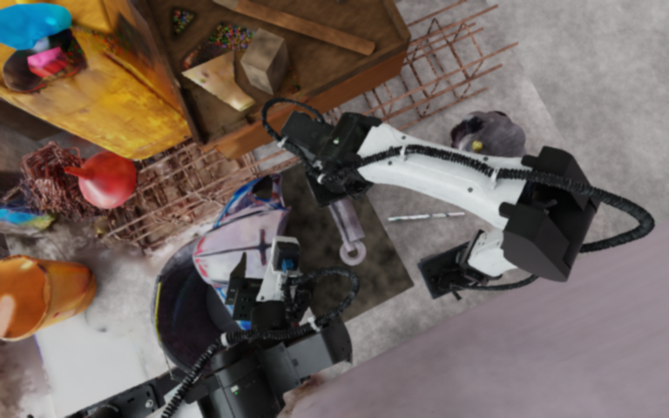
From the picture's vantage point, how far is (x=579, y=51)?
1.191 metres

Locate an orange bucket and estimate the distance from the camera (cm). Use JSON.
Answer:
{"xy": [64, 295], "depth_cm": 92.8}

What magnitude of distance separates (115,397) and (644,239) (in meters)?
1.373

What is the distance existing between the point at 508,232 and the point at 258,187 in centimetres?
68.1

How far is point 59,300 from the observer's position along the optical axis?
0.910 m

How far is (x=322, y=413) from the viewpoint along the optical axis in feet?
2.546

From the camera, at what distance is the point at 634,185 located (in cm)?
111.3

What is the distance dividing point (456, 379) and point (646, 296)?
0.354 m

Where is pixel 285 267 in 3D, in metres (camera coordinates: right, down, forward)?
(-0.059, 0.071, 0.418)

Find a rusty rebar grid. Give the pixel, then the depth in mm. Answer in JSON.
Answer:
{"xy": [257, 163], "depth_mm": 899}

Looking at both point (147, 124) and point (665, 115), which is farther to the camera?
point (665, 115)

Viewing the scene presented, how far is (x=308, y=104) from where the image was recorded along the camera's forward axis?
73.0 centimetres

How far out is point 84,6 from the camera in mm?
572

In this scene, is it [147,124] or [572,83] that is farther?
[572,83]

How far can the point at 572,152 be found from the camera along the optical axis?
1.132 metres

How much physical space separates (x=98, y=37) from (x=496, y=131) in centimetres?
102.4

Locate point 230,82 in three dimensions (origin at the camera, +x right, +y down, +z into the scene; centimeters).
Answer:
(-20.2, -24.6, 67.3)

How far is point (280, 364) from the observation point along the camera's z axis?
384 mm

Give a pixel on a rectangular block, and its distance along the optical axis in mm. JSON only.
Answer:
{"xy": [265, 60], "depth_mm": 598}

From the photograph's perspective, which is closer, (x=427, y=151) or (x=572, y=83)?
(x=427, y=151)

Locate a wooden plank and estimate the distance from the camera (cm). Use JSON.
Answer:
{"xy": [348, 40], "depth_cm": 67.7}
